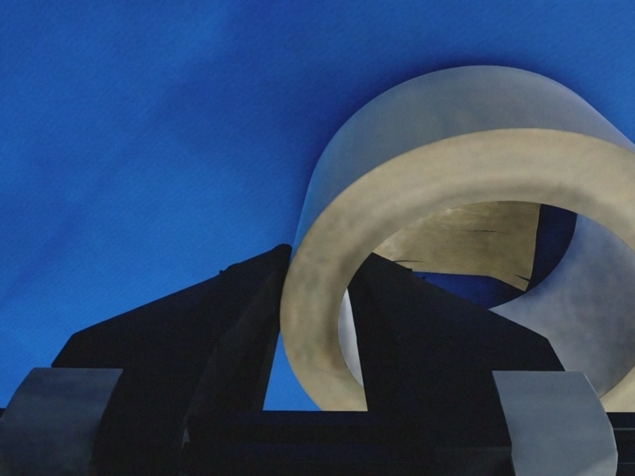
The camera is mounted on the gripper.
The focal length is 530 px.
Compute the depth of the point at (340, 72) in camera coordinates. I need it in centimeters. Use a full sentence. The point at (340, 72) appears at a camera distance of 17.1 centimeters.
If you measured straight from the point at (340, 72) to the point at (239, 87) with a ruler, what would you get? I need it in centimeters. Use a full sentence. The distance of the point at (340, 72) from the point at (239, 87) is about 3.4 centimeters.
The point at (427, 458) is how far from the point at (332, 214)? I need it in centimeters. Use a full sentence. As the crow flies, the point at (332, 214) to the point at (427, 458) is 6.2 centimeters.
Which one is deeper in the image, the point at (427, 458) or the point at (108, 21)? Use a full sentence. As for the point at (108, 21) and the point at (427, 458), the farther away is the point at (108, 21).
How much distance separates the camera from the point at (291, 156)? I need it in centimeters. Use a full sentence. The estimated depth of the point at (291, 156) from the camera is 18.9 centimeters.
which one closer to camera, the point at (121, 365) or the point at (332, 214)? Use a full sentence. Depth-wise, of the point at (121, 365) and the point at (332, 214), the nearer is the point at (121, 365).
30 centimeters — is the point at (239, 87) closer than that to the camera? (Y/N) Y.
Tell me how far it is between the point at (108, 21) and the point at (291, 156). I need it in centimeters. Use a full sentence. The segment joining the point at (108, 21) and the point at (291, 156) has a length of 7.3 centimeters.
